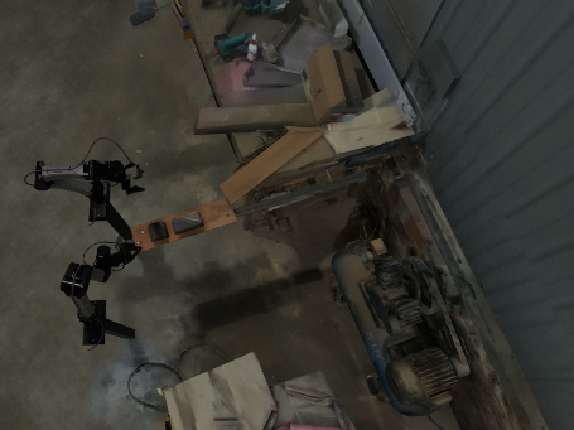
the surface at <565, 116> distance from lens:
1.64m
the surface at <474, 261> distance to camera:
2.37m
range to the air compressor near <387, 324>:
2.20m
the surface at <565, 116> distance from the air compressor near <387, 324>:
1.09m
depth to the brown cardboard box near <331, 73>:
2.25m
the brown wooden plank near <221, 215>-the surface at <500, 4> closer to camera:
The surface at <500, 4>
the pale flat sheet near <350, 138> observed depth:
2.37m
